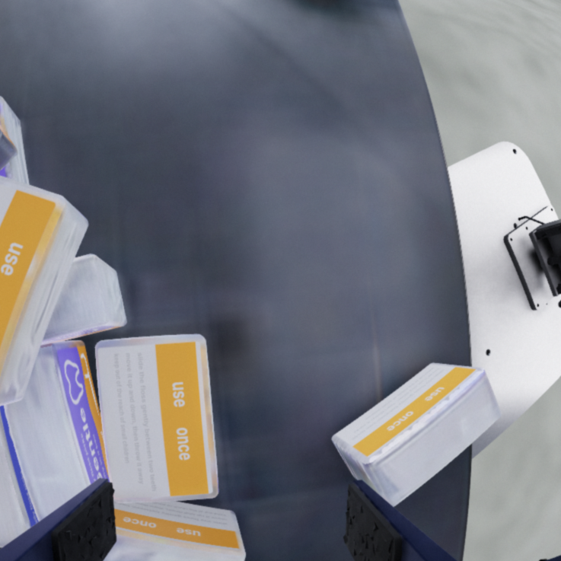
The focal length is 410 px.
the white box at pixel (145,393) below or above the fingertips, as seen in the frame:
above
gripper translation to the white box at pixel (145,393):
4.4 cm left, 4.1 cm up and 5.5 cm forward
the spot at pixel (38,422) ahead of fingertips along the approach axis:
2.8 cm
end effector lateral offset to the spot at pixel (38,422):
8.9 cm left
